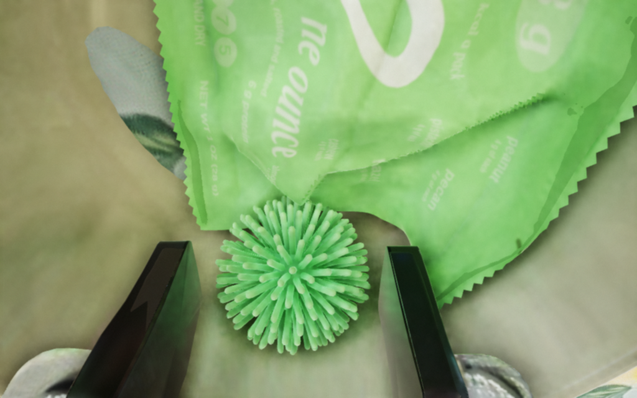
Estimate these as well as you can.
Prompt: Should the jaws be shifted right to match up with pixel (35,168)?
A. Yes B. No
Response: B.

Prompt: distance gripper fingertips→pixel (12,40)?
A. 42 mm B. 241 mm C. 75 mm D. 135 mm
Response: C.

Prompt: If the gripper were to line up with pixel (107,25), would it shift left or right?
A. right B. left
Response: B.

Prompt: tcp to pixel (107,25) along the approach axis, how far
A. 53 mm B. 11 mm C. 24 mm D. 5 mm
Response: C.

